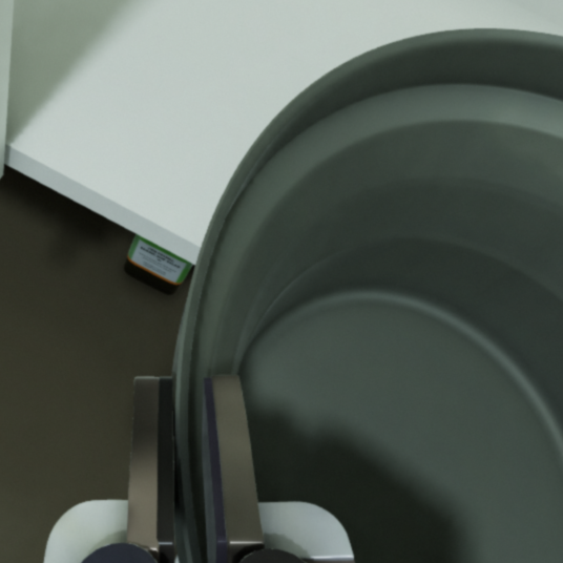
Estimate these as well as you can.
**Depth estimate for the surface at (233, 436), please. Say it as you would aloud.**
five inches

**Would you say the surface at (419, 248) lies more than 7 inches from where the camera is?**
yes

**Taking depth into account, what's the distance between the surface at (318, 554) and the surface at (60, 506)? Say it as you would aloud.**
twenty-five inches

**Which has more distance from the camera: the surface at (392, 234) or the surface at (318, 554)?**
the surface at (392, 234)

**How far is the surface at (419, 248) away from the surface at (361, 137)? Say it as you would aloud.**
three inches

